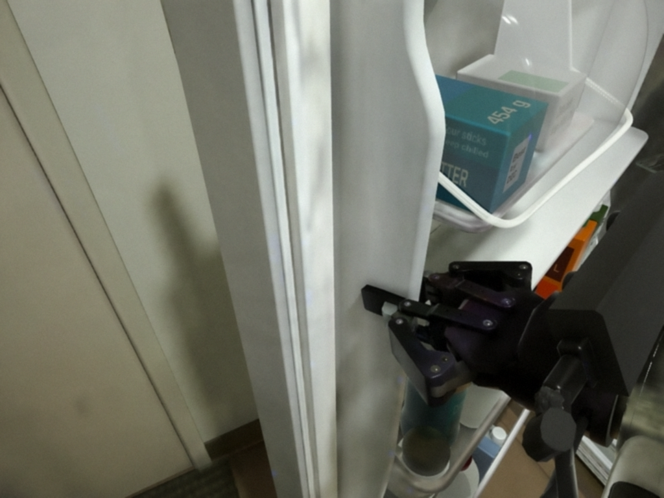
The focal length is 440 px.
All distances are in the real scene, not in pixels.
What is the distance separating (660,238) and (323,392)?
307 mm

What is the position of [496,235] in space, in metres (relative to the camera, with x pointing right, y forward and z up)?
(0.187, 0.502, 0.015)

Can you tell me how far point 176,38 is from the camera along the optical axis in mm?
245

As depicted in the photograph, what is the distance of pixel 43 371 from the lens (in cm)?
75.9

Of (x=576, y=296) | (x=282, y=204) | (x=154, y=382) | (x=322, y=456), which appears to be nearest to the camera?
(x=576, y=296)

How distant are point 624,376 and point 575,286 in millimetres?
35

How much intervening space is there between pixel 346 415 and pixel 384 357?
0.147m

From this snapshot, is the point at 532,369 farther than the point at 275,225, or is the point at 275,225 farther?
the point at 275,225

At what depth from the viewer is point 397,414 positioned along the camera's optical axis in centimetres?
42.5

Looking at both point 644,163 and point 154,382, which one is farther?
point 644,163

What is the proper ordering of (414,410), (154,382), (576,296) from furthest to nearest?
(154,382)
(414,410)
(576,296)

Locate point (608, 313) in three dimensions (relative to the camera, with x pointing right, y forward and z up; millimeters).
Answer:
(96, 154, -22)

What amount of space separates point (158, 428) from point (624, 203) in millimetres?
1207

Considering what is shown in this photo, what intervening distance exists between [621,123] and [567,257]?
0.252 metres

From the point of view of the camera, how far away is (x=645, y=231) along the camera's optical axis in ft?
0.605

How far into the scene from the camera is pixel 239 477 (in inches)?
43.65

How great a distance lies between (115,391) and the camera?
0.862m

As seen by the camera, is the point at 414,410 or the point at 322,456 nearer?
the point at 322,456

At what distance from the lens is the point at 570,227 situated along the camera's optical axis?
1.683 feet

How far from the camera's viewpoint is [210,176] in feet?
0.975

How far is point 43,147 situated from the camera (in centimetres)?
55.1

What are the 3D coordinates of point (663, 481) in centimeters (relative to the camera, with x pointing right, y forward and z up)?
(14.6, 19.4, -10.2)

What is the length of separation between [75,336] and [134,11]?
0.525 metres
